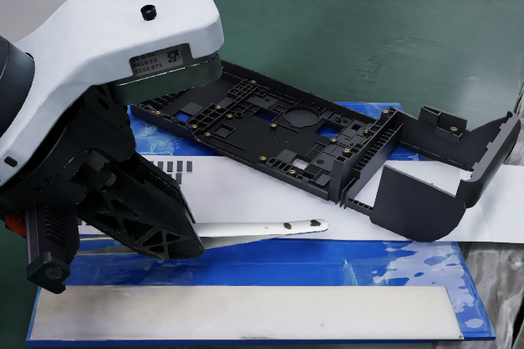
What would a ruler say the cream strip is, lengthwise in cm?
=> Looks like 19.2 centimeters.
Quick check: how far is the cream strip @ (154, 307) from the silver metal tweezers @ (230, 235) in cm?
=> About 4.8 centimeters apart.
